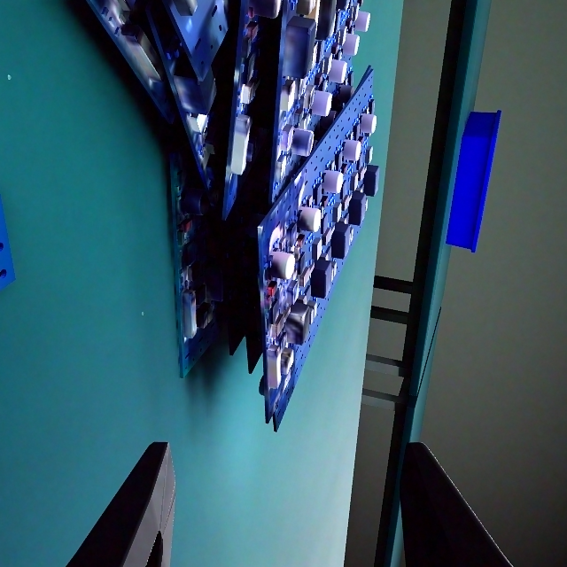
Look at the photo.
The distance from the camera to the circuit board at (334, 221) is 14.1 in.
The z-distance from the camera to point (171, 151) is 10.1 in.
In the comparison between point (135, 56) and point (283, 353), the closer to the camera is point (135, 56).
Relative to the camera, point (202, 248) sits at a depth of 11.6 in.
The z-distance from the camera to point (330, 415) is 27.5 in.
